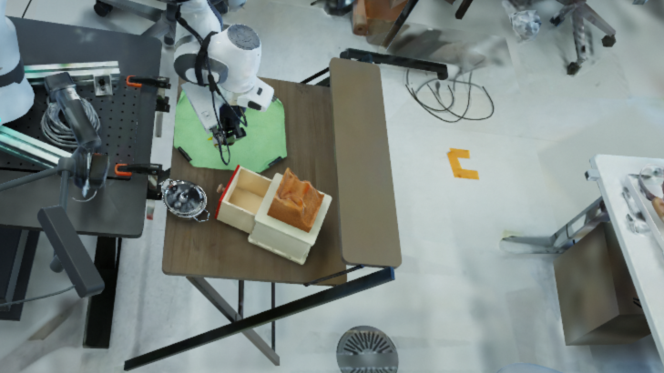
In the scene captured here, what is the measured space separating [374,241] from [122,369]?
100.8cm

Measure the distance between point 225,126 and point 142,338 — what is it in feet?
3.044

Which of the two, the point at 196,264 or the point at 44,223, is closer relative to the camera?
the point at 44,223

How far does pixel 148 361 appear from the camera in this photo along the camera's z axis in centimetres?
198.5

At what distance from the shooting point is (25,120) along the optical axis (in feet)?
5.020

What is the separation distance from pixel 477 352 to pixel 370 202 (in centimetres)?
109.0

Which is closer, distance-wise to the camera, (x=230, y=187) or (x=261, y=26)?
(x=230, y=187)

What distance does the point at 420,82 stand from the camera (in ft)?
10.075

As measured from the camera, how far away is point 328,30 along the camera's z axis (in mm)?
3079

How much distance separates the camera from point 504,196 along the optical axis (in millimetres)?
2854

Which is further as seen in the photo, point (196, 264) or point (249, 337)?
point (249, 337)

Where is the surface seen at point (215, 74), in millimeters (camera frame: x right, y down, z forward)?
(-240, -232, 1361)

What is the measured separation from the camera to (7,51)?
1323 millimetres

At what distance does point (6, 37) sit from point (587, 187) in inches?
98.98

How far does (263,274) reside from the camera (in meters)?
1.582

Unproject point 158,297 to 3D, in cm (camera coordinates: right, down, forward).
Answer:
(-58.0, 37.1, 221.4)

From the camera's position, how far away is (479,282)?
259.4cm
